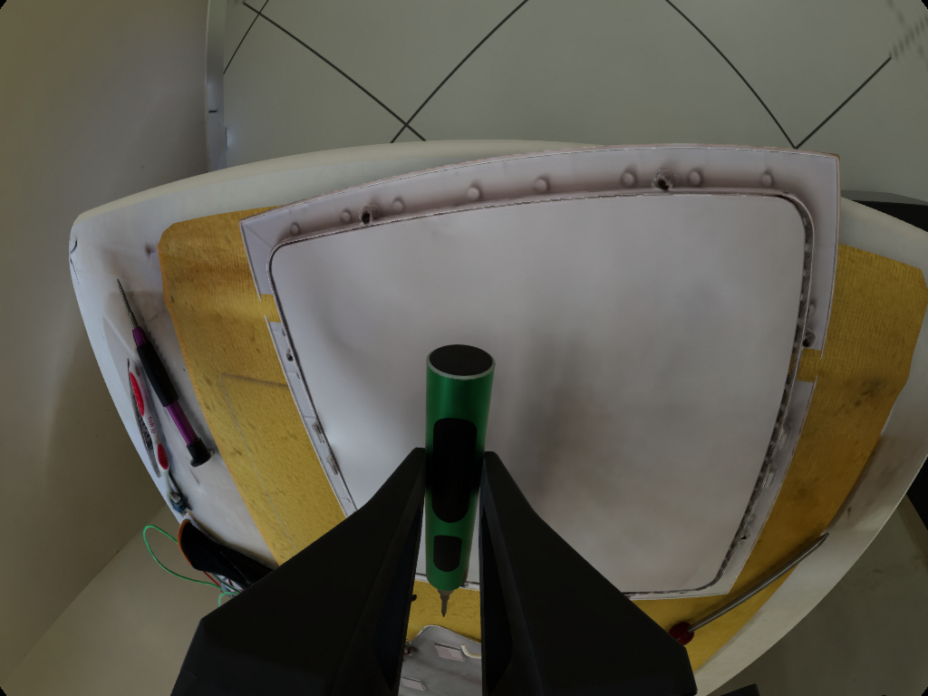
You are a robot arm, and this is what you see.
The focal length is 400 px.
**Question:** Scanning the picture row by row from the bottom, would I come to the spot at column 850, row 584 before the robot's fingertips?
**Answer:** yes

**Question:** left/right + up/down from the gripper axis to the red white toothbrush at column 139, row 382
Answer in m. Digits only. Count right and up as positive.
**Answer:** [-0.233, -0.044]

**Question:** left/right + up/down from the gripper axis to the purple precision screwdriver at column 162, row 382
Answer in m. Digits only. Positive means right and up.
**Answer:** [-0.190, -0.033]

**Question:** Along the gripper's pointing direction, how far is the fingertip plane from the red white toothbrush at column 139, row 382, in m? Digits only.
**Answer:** 0.095

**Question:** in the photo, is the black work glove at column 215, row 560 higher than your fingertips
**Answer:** no

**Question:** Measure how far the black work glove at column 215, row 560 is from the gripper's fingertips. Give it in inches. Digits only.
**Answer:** 14.3

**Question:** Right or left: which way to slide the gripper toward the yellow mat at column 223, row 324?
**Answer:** left

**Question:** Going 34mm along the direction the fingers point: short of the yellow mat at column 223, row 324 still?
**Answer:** yes

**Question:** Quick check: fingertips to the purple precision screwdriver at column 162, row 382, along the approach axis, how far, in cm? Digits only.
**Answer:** 8.2

